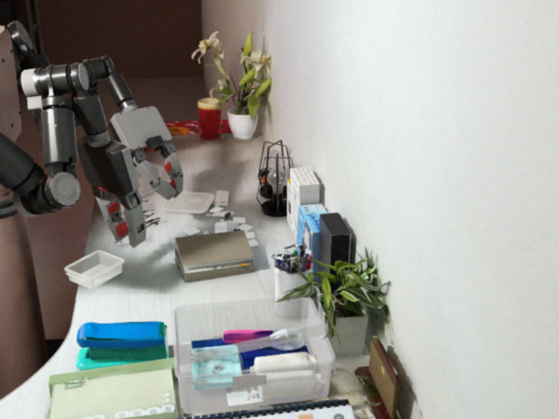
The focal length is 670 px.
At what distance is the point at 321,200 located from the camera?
1.75m

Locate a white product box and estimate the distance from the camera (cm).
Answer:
(310,191), 169.4 cm

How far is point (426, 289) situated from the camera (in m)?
1.07

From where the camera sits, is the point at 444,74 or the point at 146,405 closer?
the point at 444,74

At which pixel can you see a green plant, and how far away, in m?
(350,326), 1.335 m

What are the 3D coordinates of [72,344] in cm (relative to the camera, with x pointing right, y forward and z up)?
(-43.2, 139.6, -28.3)

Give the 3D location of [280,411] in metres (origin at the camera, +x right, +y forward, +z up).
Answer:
(0.001, 1.156, -0.351)

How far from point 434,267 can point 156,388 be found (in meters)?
0.56

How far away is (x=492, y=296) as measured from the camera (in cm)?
84.9

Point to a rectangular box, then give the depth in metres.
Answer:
[230,253], 1.656 metres

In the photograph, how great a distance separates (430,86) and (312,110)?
791 millimetres

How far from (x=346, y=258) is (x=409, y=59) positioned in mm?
530

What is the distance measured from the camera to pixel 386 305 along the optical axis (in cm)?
128.1

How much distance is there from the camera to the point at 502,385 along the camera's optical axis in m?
0.84

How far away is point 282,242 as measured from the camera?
182.3cm

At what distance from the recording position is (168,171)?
1838mm

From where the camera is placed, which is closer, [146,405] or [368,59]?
[146,405]

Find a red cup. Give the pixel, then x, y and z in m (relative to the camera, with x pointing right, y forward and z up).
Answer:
(211,119), at (-0.258, 2.522, 0.342)

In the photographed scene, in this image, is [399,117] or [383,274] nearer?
[399,117]

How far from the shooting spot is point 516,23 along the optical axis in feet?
2.46

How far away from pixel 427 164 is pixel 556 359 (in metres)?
0.40
